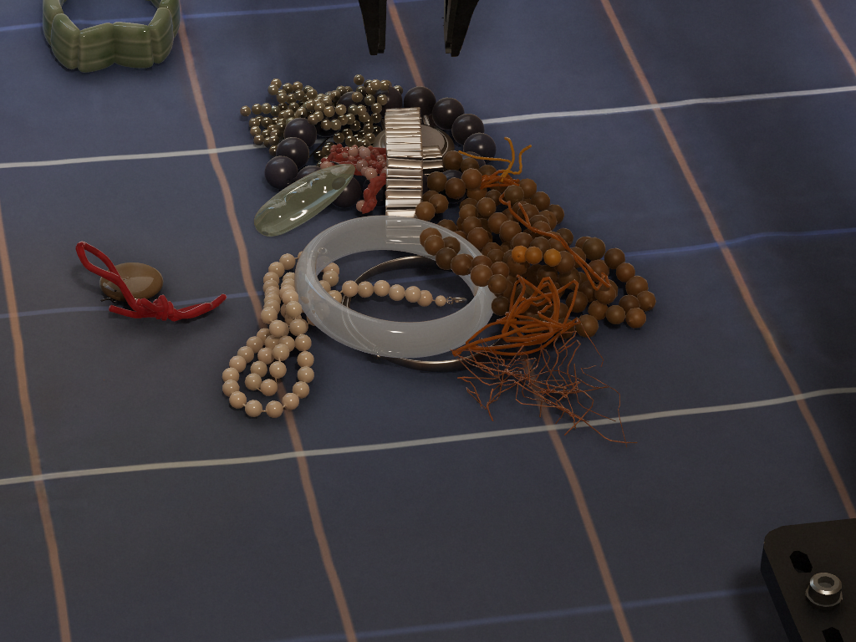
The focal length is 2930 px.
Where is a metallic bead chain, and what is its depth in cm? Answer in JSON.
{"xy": [282, 110], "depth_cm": 119.9}
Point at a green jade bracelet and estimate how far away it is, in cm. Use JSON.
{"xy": [85, 46], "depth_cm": 121.1}
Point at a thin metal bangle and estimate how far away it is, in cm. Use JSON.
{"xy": [429, 263], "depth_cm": 112.4}
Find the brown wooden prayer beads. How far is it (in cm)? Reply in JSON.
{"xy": [521, 247], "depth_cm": 108.7}
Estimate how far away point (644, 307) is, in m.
1.105
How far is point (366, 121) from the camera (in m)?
1.187
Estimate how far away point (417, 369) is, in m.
1.073
